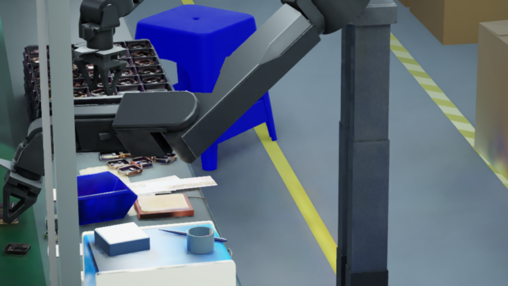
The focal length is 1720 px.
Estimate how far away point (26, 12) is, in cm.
481.8
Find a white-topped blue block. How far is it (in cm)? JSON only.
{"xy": [123, 235], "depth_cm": 289.2}
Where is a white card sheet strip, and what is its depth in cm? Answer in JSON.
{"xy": [167, 186], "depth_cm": 348.6}
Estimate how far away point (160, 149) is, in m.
3.163
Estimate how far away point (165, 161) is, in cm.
362.5
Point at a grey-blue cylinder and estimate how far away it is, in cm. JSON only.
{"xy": [201, 242], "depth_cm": 286.3}
